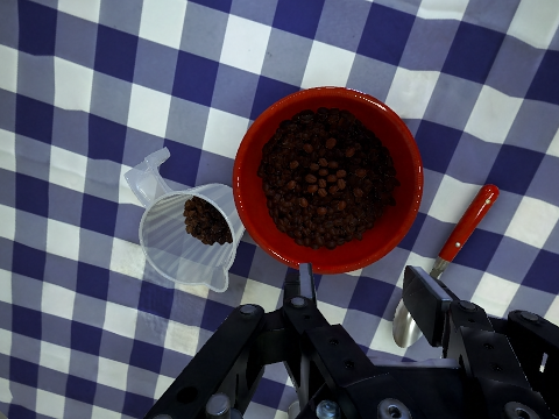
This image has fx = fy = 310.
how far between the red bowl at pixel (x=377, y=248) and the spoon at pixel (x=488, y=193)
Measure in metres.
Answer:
It's about 0.123 metres.
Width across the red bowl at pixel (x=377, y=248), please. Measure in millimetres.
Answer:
I'd put it at 162 millimetres.
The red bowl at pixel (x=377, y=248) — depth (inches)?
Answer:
11.1 inches or so.
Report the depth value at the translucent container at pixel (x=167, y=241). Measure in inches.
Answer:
Maybe 11.6 inches.
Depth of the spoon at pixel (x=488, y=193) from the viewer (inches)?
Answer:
Around 11.7 inches.
